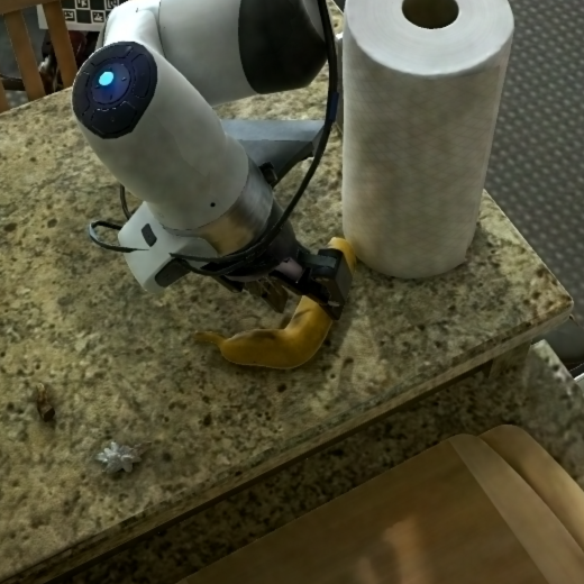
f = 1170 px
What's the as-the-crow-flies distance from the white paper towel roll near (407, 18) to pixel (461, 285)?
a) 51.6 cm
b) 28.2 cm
b
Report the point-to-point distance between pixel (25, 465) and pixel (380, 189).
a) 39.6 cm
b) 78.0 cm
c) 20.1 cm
a
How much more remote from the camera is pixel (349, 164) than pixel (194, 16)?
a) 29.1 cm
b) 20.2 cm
b
